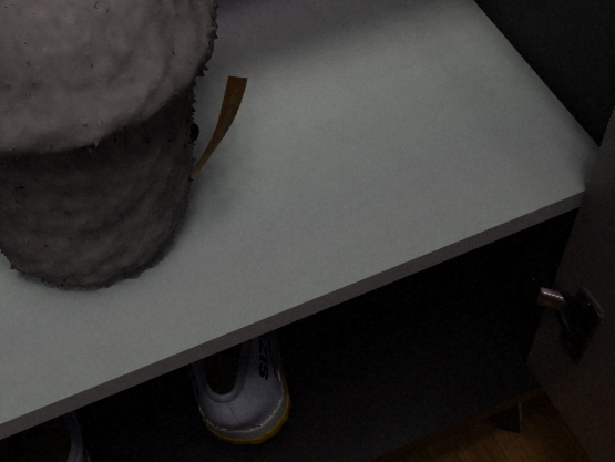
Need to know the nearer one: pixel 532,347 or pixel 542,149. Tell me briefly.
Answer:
Pixel 542,149.
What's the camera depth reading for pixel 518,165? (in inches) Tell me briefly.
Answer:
Roughly 17.7 in.
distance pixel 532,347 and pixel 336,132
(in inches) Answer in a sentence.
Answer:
The distance is about 8.4 in.
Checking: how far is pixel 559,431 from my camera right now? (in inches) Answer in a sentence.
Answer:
The camera is 27.6 in from pixel 559,431.
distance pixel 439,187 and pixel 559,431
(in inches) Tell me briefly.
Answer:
Just about 13.6 in.
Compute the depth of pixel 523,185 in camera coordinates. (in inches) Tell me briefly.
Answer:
Maybe 17.4 in.
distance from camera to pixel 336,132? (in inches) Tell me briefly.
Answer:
Looks like 18.6 in.
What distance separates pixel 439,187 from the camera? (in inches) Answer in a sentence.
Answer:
I'd estimate 17.5 in.
